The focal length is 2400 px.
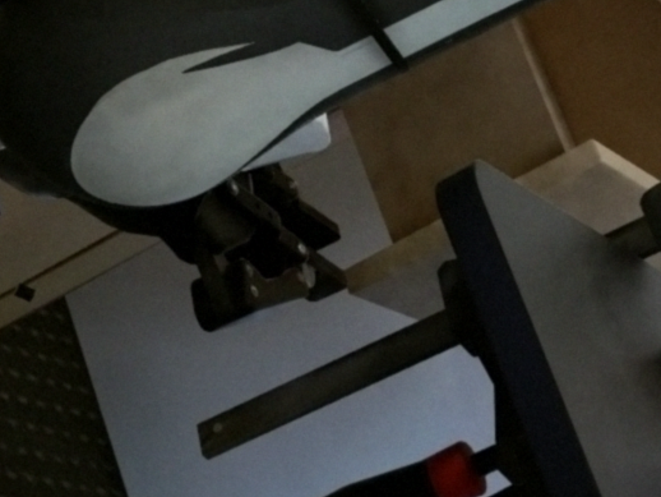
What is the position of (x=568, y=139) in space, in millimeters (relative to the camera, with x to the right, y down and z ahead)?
(149, -68, 1509)

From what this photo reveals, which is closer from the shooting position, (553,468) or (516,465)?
(553,468)

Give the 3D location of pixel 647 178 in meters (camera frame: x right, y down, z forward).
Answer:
(0.152, -0.034, 1.152)

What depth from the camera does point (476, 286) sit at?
0.799 metres

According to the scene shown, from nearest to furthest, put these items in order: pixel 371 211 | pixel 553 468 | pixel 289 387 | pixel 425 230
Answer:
pixel 553 468
pixel 289 387
pixel 425 230
pixel 371 211

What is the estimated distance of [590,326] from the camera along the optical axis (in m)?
0.848

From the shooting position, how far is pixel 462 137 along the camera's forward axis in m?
1.148

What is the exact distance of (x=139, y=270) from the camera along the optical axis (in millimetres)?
2128

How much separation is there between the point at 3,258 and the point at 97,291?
19.22 inches

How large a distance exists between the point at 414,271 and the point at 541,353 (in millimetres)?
355

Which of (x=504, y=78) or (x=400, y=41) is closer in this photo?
(x=400, y=41)

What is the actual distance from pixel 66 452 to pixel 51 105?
1298 mm

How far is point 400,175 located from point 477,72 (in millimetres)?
62

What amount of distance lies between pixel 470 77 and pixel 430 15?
1.168 ft

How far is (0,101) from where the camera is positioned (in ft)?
2.611

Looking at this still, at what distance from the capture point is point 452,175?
0.819 metres

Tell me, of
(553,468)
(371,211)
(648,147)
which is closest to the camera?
(553,468)

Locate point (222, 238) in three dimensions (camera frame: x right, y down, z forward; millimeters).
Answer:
(-45, -4, 1009)

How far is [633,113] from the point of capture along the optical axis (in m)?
1.503

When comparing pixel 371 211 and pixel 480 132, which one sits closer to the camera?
pixel 480 132

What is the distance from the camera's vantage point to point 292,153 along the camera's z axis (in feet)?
3.037

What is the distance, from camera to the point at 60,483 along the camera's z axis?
6.625ft

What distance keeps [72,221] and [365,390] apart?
438mm
